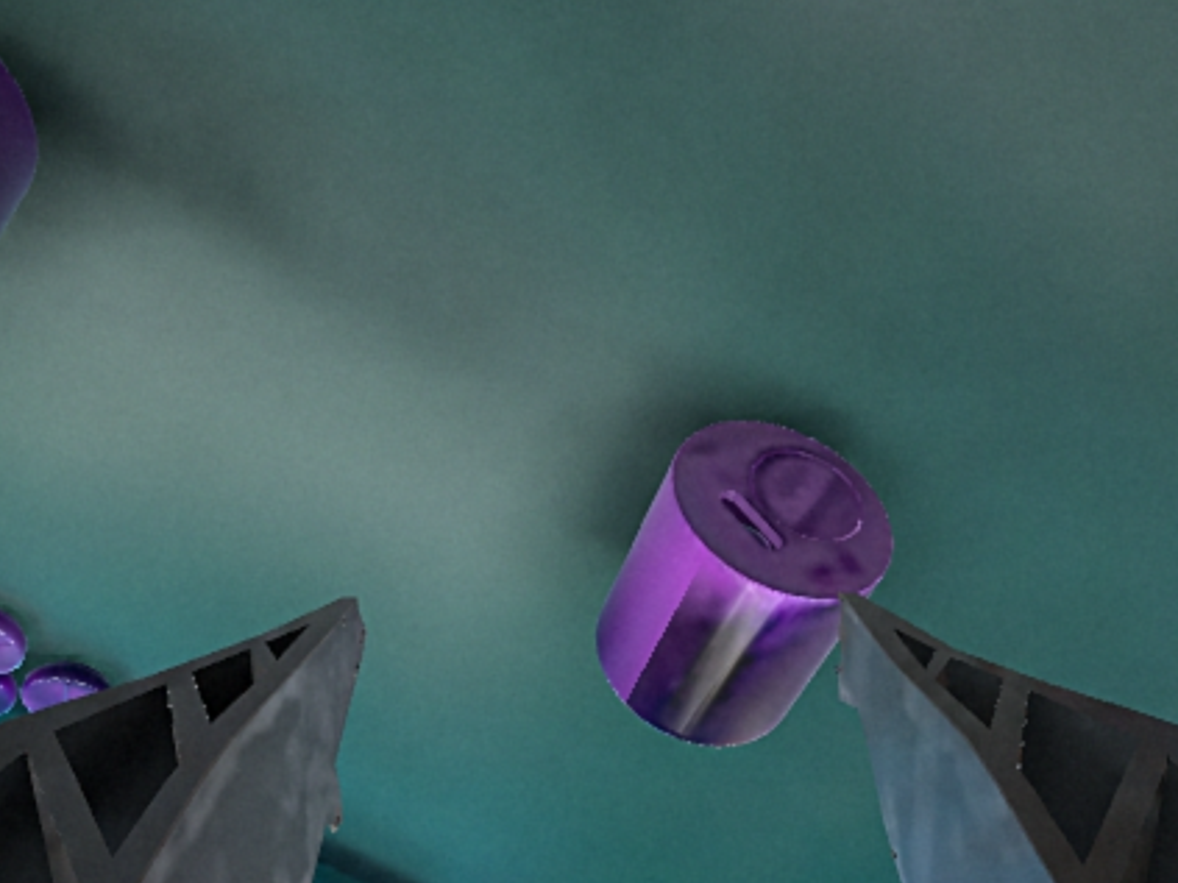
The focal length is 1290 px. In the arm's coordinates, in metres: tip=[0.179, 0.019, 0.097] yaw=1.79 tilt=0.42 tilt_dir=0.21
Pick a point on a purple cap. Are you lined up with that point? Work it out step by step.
Purple cap: at (747, 642)
Where the gripper would land: (603, 384)
Gap right in the image ≈ 0.016 m
Gap up in the image ≈ -0.013 m
Image right, in the arm's axes = (cos(yaw), sin(yaw)) = (cos(1.79), sin(1.79)) = (-0.217, 0.976)
Image up, in the arm's axes = (-sin(yaw), cos(yaw)) = (-0.976, -0.217)
Move = gap right × image right + gap up × image up = 0.016 × (-0.217, 0.976) + (-0.013) × (-0.976, -0.217) = (0.009, 0.018) m
Goal = tip + move = (0.179, 0.019) + (0.009, 0.018) = (0.188, 0.037) m
Distance to move = √(0.009² + 0.018²) = 0.02012 m
Lined up (within 0.02 m)? 0.02012 ≥ 0.02, so no
